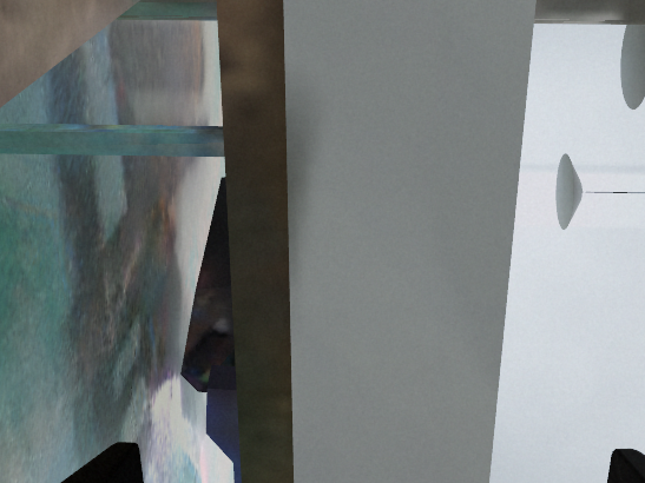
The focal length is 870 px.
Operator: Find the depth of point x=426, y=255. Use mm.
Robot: Approximately 70 millimetres.
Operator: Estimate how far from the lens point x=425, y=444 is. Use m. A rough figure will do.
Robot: Roughly 0.08 metres from the viewpoint.
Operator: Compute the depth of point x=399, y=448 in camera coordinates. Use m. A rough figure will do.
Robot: Roughly 0.08 metres from the viewpoint.
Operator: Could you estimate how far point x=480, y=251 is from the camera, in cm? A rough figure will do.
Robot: Maybe 7 centimetres.
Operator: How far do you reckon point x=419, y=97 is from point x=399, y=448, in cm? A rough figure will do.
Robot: ~3 centimetres
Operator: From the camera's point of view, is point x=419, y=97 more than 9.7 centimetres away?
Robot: no
